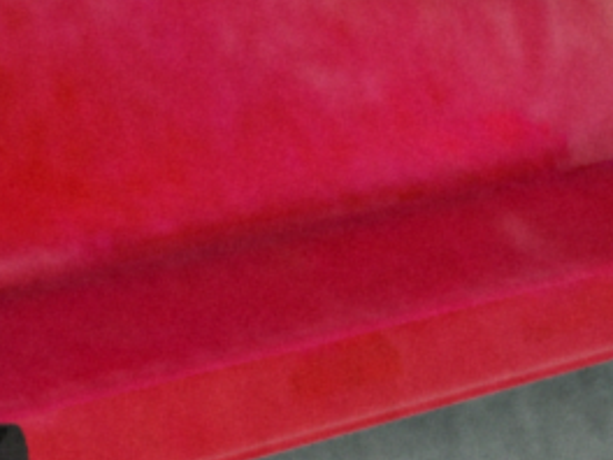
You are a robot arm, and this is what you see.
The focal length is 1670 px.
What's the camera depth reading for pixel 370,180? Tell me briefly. Estimated at 9.6 inches.
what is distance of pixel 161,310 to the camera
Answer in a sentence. I'd estimate 8.6 inches.
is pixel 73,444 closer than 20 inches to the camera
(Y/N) Y
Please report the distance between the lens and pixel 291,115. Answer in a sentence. It's about 9.4 inches away.
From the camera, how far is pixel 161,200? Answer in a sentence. I'd say 9.1 inches.
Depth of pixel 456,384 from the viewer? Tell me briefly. Looks like 8.8 inches.
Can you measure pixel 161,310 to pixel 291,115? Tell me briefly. approx 1.5 inches
